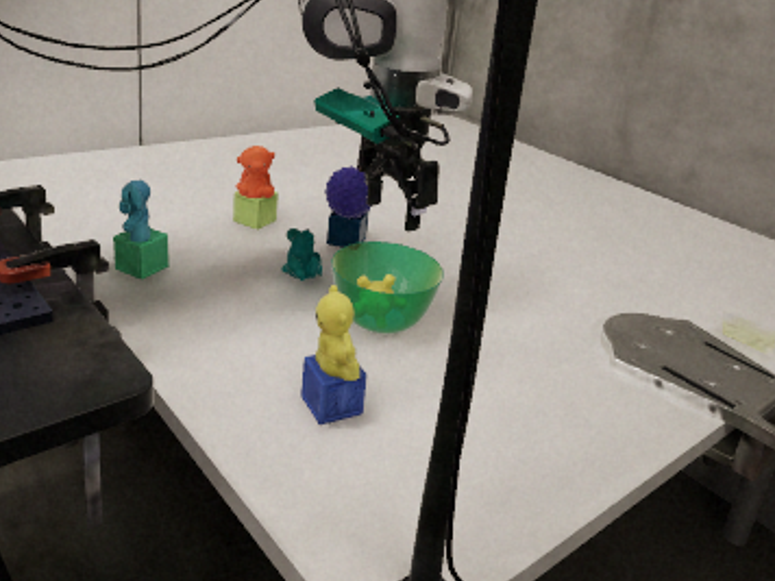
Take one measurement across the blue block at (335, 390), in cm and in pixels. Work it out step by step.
Actual span ≈ 7.4 cm
Edge pixels: (300, 387), (365, 394)
Span in the image = √((365 − 300)² + (394 − 387)²) = 65 px
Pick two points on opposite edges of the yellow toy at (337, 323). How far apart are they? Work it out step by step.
Actual span ≈ 9.0 cm
Edge pixels: (337, 291), (337, 376)
Span in the image = 376 − 291 = 85 px
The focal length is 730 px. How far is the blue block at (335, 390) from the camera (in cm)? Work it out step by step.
Depth = focal length × actual span ÷ span in the image = 730 × 7.4 ÷ 65 = 83.1 cm
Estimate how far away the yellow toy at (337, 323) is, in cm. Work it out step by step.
Depth = focal length × actual span ÷ span in the image = 730 × 9.0 ÷ 85 = 77.3 cm
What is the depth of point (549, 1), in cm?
179.4
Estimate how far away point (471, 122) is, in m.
2.062
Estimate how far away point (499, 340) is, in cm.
98.9
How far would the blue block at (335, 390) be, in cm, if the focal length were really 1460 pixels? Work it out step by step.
Depth = focal length × actual span ÷ span in the image = 1460 × 7.4 ÷ 65 = 166.2 cm
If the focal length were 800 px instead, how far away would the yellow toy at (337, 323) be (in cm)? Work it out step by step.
Depth = focal length × actual span ÷ span in the image = 800 × 9.0 ÷ 85 = 84.7 cm
